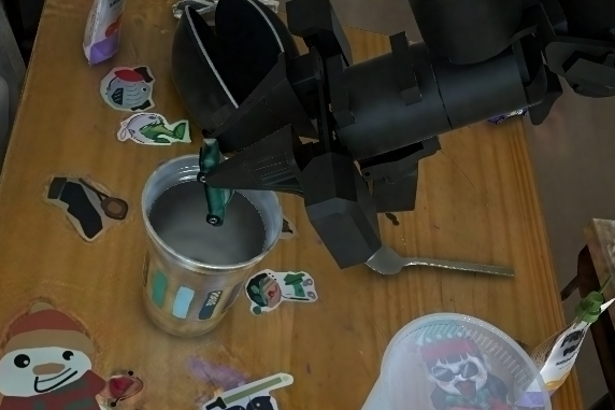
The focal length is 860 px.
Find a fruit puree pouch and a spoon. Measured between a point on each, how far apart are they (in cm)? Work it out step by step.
Fruit puree pouch: at (105, 34), depth ≈ 77.8 cm
Spoon: at (391, 264), depth ≈ 76.6 cm
Offset across the image ≈ 33.0 cm
Depth offset = 77.8 - 76.6 = 1.2 cm
Distance = √(offset across the image² + depth offset²) = √(33.0² + 1.2²) = 33.0 cm
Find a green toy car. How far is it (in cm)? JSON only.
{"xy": [214, 158], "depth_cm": 54.2}
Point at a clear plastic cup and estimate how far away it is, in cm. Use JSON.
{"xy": [438, 381], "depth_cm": 63.4}
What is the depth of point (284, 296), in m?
0.71
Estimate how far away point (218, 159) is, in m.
0.55
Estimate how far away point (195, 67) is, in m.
0.77
